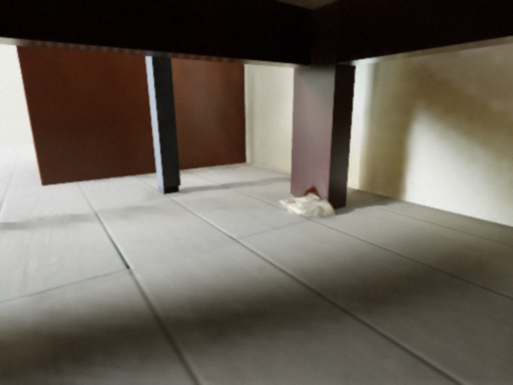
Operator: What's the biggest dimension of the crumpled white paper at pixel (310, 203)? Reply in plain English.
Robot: Somewhere around 9.4 cm.
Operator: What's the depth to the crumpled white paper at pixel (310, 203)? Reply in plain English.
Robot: Close to 60.0 cm.
